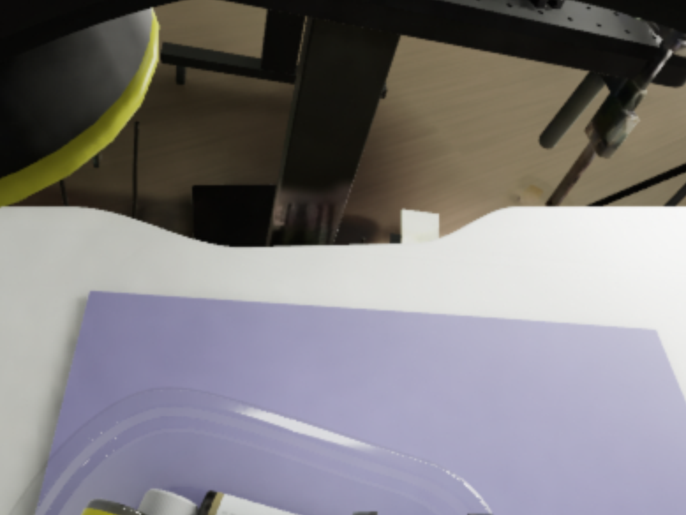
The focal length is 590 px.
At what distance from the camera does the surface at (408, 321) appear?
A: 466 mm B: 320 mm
B
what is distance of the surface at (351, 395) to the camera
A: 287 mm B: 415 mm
A
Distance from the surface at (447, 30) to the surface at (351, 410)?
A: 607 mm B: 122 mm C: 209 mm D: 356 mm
D
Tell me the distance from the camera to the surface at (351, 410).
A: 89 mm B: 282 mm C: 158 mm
B
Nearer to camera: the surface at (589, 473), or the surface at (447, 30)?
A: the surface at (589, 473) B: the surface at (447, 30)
A
